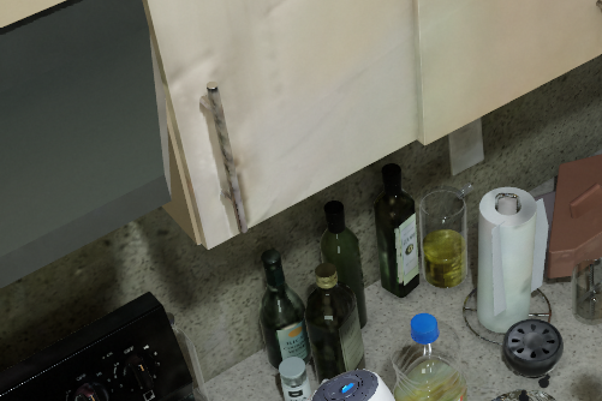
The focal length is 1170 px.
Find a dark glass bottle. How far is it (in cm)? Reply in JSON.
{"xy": [327, 319], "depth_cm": 176.9}
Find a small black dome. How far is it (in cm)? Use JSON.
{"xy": [537, 358], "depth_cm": 185.2}
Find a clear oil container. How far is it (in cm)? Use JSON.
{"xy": [439, 225], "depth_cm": 193.2}
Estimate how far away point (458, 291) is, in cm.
204.3
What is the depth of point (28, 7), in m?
0.986
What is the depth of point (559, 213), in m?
1.986
